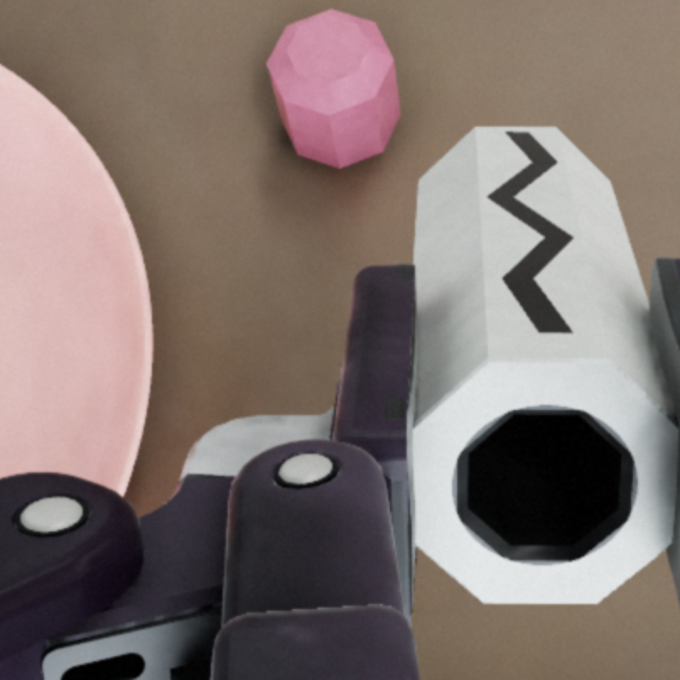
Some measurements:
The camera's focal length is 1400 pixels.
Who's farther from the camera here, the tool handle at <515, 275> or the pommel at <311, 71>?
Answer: the pommel
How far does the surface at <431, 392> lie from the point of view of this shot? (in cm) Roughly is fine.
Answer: 13 cm
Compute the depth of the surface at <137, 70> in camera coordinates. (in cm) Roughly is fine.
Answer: 37 cm
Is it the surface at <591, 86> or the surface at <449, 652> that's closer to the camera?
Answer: the surface at <449, 652>
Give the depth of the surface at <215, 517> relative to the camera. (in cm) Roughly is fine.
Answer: 11 cm
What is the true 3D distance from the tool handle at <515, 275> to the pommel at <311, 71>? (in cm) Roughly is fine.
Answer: 19 cm
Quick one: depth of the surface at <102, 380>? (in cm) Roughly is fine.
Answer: 32 cm
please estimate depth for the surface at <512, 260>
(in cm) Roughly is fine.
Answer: 14 cm
